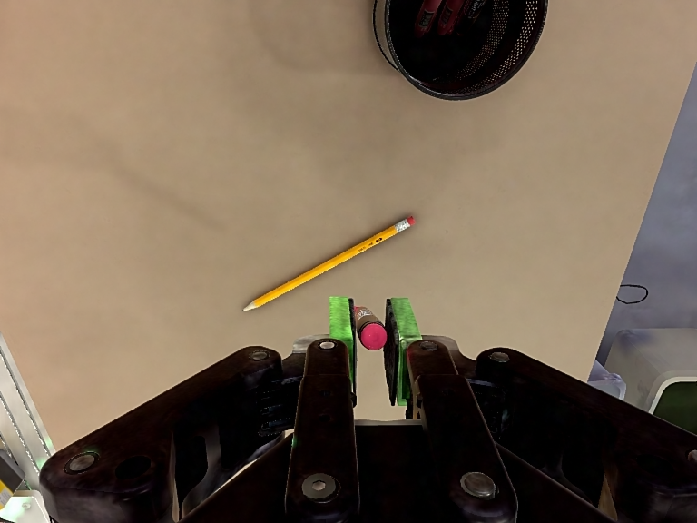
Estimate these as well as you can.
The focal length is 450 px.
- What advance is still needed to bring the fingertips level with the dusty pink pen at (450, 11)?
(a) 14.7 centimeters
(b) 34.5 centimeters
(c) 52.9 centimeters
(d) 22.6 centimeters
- a
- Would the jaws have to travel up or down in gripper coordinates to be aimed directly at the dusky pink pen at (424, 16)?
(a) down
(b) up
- b
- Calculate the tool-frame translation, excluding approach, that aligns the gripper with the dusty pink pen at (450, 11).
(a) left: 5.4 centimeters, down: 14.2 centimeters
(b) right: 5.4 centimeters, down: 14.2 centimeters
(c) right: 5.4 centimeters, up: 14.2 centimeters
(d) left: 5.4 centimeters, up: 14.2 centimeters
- c
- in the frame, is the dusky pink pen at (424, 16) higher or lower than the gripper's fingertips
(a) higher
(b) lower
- a
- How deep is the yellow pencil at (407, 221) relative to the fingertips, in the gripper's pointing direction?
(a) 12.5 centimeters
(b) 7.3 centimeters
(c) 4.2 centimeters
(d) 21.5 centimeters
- d
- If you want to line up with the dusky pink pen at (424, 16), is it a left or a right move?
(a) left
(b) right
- b
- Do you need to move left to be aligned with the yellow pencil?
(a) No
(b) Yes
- a
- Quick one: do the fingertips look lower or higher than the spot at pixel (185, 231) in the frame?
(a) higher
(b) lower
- b
